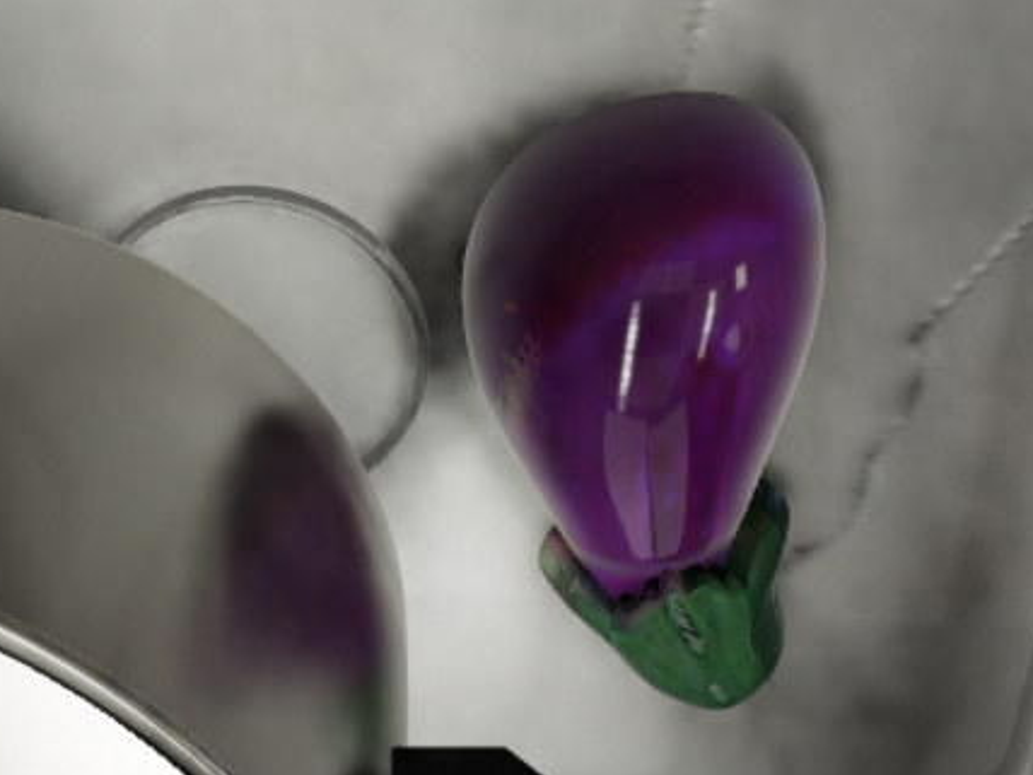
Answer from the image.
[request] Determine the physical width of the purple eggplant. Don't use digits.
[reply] three centimetres
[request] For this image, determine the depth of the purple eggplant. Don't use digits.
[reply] seventeen centimetres
